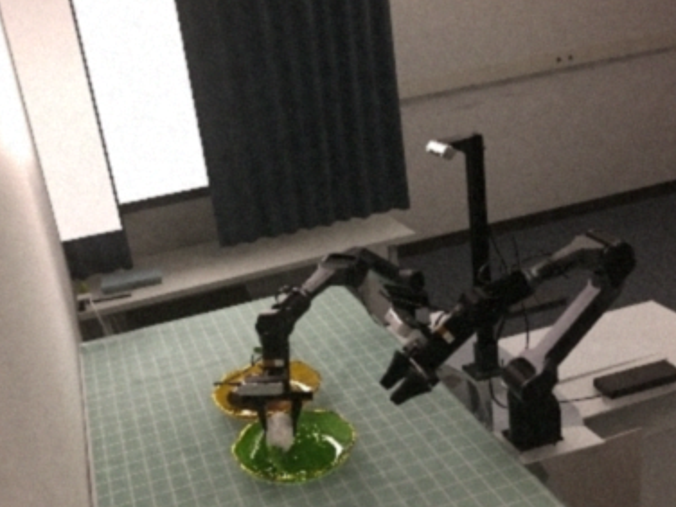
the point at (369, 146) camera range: 301 centimetres
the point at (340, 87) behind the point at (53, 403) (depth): 154 centimetres
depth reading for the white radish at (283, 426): 164 centimetres
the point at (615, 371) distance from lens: 193 centimetres
